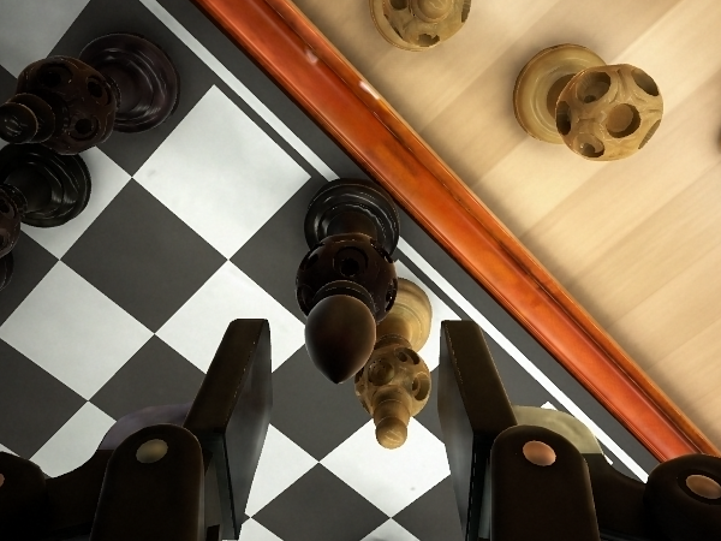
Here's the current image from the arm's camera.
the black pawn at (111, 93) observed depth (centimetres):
14.8
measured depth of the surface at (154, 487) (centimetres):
7.5
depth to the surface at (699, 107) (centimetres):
20.7
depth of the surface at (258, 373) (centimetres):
11.1
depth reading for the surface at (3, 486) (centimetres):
7.5
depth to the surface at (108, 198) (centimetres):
20.1
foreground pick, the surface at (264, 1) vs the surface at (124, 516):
surface at (124, 516)
